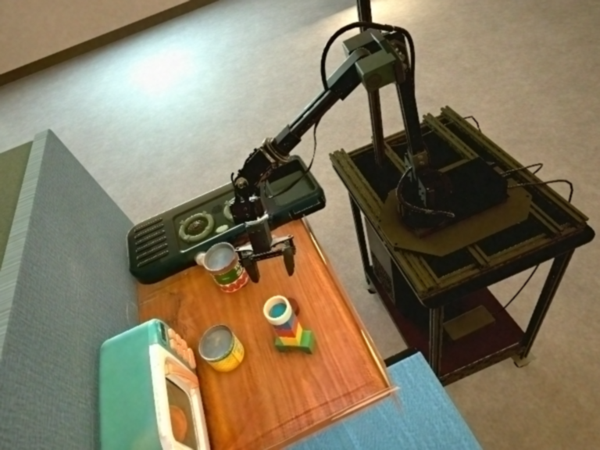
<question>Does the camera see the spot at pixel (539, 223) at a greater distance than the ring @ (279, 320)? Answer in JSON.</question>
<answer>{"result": true}</answer>
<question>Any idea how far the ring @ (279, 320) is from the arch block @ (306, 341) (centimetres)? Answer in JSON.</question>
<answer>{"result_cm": 10.3}</answer>
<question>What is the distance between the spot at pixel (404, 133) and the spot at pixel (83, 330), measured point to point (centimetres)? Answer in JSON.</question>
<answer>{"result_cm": 84.6}</answer>
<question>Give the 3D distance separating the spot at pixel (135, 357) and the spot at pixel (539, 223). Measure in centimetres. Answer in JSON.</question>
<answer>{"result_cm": 75.1}</answer>
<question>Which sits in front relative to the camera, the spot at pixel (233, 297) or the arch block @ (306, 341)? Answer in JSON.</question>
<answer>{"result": "arch block @ (306, 341)"}</answer>
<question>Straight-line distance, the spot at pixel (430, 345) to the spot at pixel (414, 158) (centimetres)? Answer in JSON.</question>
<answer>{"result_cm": 48.6}</answer>
